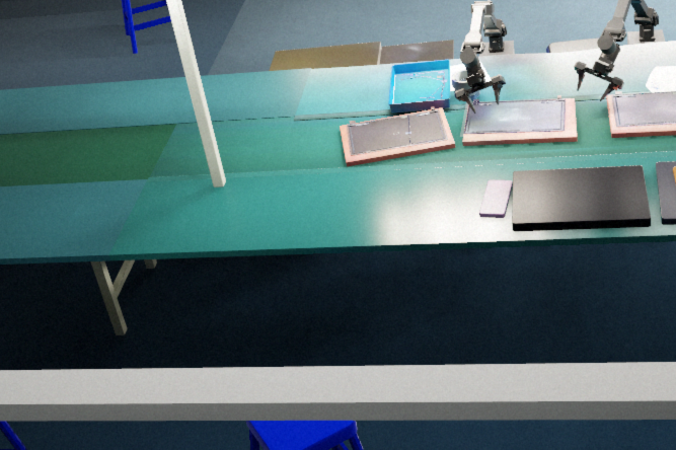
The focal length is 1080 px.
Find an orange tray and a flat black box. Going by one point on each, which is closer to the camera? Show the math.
Orange tray: pixel (556, 137), depth ≈ 388.2 cm
Flat black box: pixel (566, 209), depth ≈ 348.6 cm
Depths: 348.6 < 388.2
Closer: flat black box
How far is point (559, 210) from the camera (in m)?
3.49
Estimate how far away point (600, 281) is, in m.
4.34
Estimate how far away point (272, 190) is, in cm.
390.9
